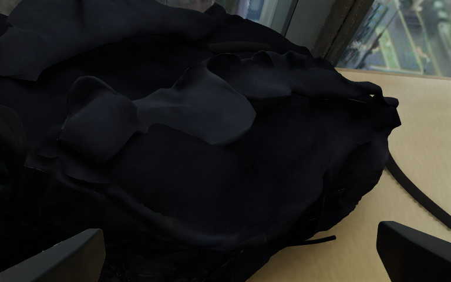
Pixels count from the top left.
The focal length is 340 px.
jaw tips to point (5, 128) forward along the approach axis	3.1 inches
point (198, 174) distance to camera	7.5 inches
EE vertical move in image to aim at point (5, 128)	up
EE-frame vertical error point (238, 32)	up 3.4 inches
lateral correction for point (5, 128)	left
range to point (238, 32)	18.2 inches
